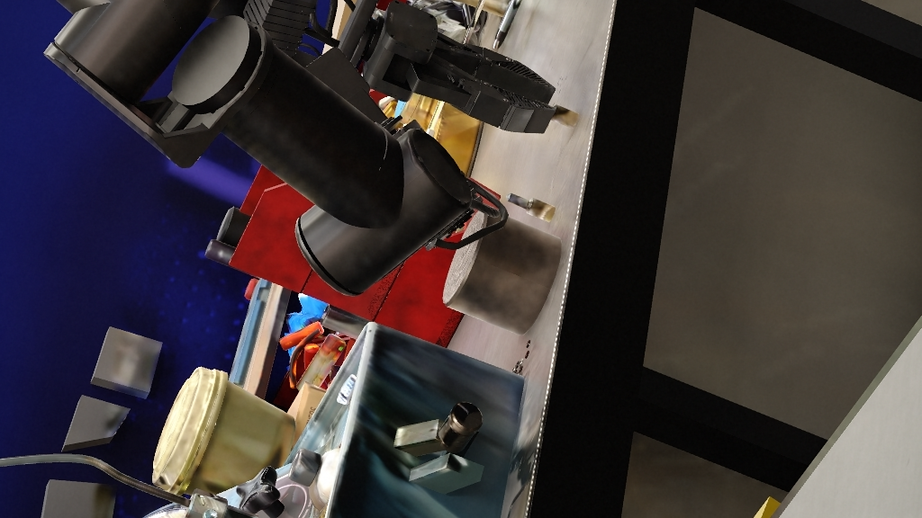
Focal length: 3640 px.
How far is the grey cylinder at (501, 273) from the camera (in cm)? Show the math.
Actual size ~ 9.0 cm
Opposite edges: (483, 320), (522, 222)
Apparent size = sqrt((522 - 483)**2 + (320 - 222)**2) = 105 px
Depth = focal length * actual size / apparent size = 3640 * 9.0 / 105 = 312.0 cm
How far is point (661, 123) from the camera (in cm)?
322.7
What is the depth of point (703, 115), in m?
4.48
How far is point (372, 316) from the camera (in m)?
3.42
